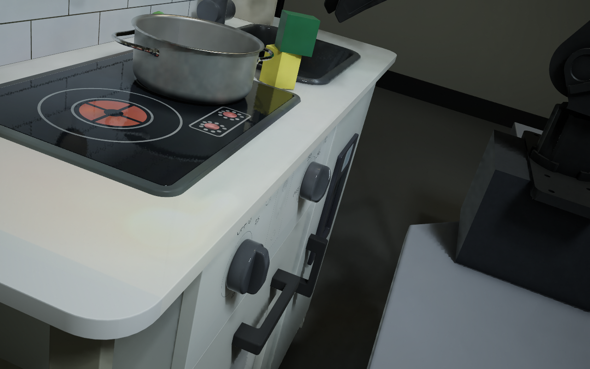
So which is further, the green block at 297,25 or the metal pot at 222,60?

green block

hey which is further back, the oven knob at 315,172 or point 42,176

oven knob at 315,172

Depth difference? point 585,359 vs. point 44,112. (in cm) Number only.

8.1

